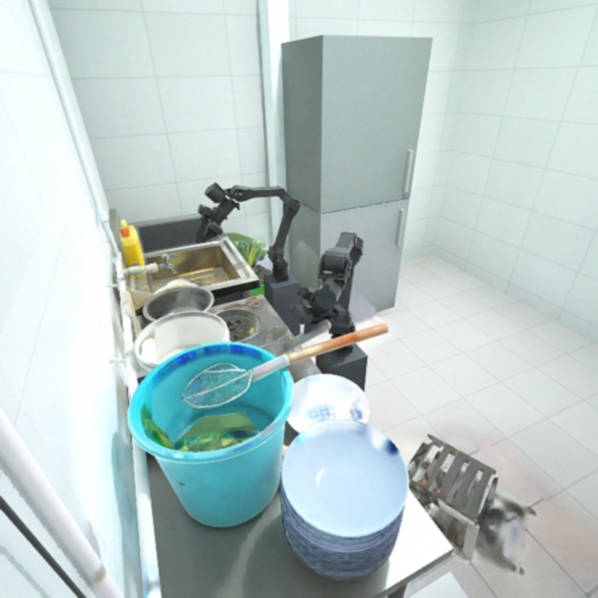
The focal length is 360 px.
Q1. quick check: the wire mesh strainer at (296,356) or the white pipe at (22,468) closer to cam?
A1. That's the white pipe.

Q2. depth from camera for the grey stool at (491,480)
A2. Roughly 1.46 metres.

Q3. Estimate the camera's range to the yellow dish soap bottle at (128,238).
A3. The depth is 1.69 metres.

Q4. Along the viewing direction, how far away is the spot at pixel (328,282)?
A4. I'd estimate 0.92 metres.

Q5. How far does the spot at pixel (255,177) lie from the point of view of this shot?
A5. Its depth is about 2.63 metres.

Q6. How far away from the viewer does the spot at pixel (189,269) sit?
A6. The camera is 2.07 metres from the spot at pixel (189,269).

